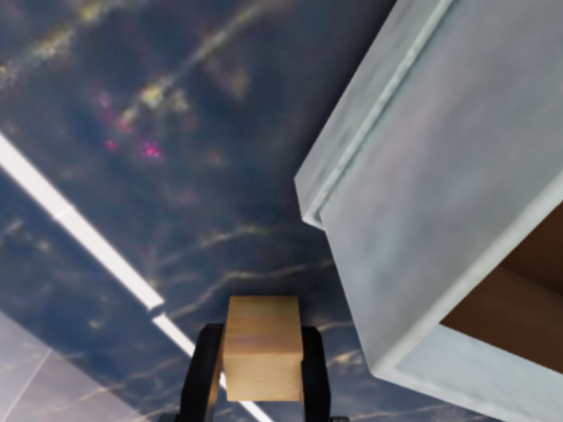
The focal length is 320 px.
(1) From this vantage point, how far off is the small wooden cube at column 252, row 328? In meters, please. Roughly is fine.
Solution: ~0.13 meters.
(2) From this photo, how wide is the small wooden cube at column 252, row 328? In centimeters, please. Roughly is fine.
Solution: ~3 centimeters.
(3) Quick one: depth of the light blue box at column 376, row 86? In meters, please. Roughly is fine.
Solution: ~0.07 meters.
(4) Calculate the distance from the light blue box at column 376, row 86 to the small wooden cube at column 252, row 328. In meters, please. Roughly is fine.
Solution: ~0.10 meters.
